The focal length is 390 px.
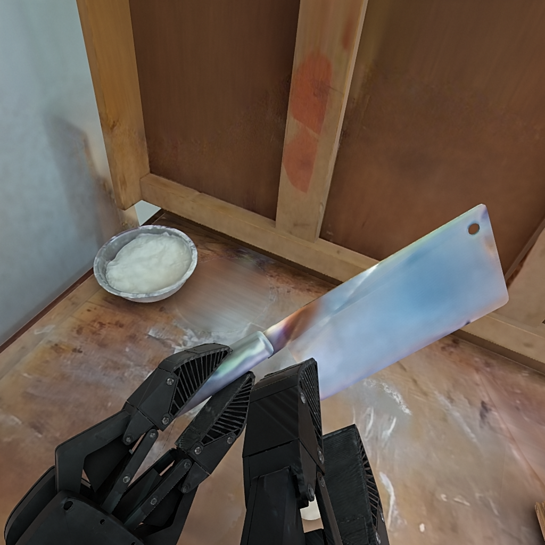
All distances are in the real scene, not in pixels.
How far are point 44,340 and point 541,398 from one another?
2.249 feet

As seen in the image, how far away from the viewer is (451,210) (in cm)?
46.6

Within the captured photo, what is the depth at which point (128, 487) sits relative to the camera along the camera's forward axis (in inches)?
10.18

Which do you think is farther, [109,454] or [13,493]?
[13,493]

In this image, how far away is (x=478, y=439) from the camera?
48.7 centimetres

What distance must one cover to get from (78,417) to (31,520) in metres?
0.272

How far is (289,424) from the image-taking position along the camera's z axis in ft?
0.511

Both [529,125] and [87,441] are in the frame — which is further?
[529,125]

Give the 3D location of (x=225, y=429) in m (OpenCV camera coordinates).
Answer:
(-0.033, 0.112, 0.278)

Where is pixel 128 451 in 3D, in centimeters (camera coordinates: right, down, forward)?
(-9.0, 11.2, 24.5)

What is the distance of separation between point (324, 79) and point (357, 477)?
39.0cm

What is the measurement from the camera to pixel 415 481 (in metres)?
0.451

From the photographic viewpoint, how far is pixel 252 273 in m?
0.649

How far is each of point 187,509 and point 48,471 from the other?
0.090 metres

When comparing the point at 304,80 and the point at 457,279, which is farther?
the point at 304,80

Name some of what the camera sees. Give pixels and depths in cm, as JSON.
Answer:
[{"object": "metal cleaver", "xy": [425, 294], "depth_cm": 29.9}, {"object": "grey bowl", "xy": [117, 245], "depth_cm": 62.0}]

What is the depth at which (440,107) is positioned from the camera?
41.0cm

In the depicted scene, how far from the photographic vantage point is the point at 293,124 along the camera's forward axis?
1.564 ft
